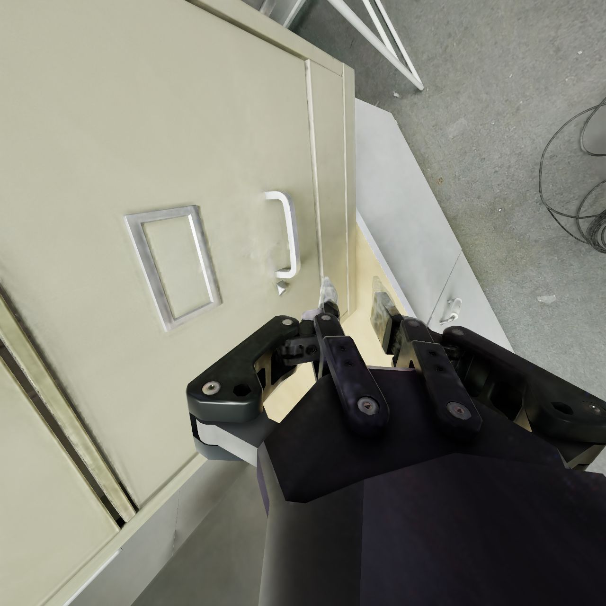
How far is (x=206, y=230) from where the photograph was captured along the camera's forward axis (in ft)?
0.732

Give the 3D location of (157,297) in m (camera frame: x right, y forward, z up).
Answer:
(-0.109, 0.196, 0.004)

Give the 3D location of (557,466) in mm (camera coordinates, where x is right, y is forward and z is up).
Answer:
(64, 66, -41)

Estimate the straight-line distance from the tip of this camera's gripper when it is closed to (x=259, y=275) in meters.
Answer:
0.127

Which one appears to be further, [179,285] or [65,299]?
[179,285]

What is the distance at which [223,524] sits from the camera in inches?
25.29

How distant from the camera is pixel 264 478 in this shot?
0.215ft

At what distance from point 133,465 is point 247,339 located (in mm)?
185

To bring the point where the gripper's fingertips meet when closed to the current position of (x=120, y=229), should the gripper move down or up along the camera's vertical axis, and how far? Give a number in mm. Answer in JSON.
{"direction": "up", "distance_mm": 34}

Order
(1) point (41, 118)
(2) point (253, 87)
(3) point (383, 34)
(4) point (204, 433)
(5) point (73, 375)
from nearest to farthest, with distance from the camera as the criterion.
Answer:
(4) point (204, 433)
(1) point (41, 118)
(5) point (73, 375)
(2) point (253, 87)
(3) point (383, 34)

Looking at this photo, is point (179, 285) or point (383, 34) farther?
point (383, 34)

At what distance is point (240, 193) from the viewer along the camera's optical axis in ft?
0.810

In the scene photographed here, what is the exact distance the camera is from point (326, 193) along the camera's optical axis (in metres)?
0.367

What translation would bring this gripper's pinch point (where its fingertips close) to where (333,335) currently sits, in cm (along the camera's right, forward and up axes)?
(-1.7, -7.6, -2.8)

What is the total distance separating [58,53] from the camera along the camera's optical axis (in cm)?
13.5

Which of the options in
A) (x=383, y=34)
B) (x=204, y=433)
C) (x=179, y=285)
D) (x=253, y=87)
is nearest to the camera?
(x=204, y=433)

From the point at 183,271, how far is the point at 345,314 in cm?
33.4

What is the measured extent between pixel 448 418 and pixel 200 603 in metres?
0.691

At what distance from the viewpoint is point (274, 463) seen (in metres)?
0.064

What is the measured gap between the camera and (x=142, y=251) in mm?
182

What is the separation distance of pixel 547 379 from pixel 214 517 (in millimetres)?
864

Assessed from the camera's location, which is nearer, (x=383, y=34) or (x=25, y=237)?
(x=25, y=237)

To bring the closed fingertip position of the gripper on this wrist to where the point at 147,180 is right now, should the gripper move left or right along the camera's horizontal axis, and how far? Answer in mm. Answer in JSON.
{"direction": "left", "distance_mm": 136}

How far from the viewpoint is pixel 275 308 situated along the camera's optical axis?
320 mm

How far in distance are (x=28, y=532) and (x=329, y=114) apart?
465 mm

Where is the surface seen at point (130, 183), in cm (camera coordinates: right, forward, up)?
(-11.3, 17.1, 7.8)

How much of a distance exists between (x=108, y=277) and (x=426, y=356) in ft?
0.623
